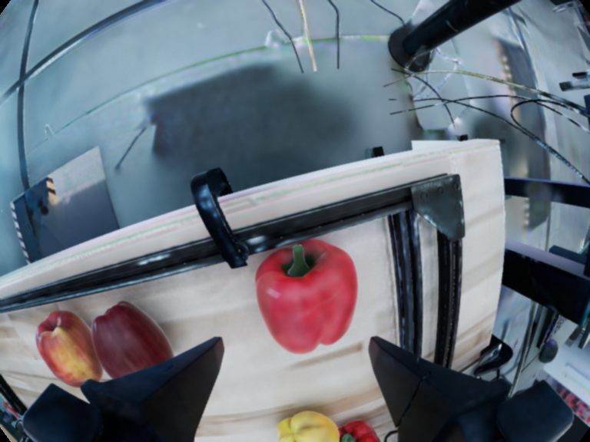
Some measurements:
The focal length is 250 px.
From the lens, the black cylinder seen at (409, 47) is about 0.890 metres away.
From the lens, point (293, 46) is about 0.907 metres away.
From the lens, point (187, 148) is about 0.948 metres away.
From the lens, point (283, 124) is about 0.981 metres away.
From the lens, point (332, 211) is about 0.191 metres away.
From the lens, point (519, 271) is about 0.372 metres away.
